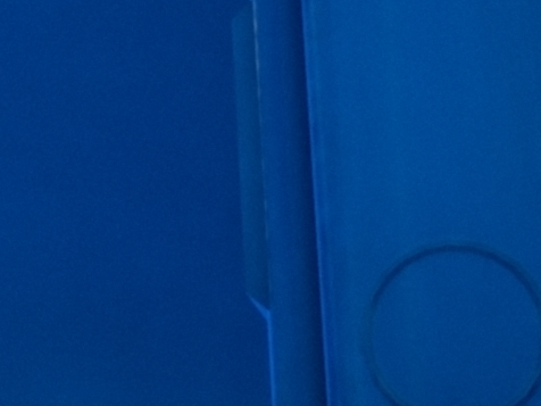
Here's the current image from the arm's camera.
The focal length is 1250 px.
Input: How far does the spot at (339, 215) lie from the point of view of this shot? (in millimetres)
Output: Roughly 77 millimetres.
Input: Which is the more distant of the spot at (425, 83) and the spot at (159, 5)?
Output: The spot at (159, 5).
Input: the depth at the spot at (322, 30)? (in millimetres)
Output: Roughly 79 millimetres.
Input: Say the depth of the spot at (298, 215). (in millimetres)
Output: Roughly 89 millimetres.
Input: How much distance separates the camera from the spot at (309, 296)? (in millimetres)
Output: Roughly 88 millimetres.
